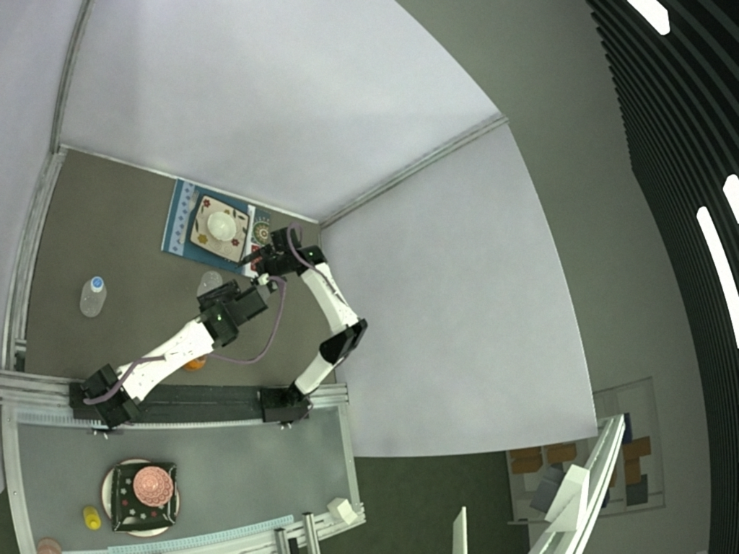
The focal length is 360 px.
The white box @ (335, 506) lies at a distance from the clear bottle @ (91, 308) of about 1.024 m.
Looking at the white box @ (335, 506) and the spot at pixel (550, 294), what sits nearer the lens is the spot at pixel (550, 294).
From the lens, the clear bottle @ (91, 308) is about 0.724 m away.
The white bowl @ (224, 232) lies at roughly 1.207 m from the camera.
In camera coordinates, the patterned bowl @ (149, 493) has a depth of 0.712 m.
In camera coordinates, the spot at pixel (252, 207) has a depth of 1.365 m.
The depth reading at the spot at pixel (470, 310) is 1.115 m.
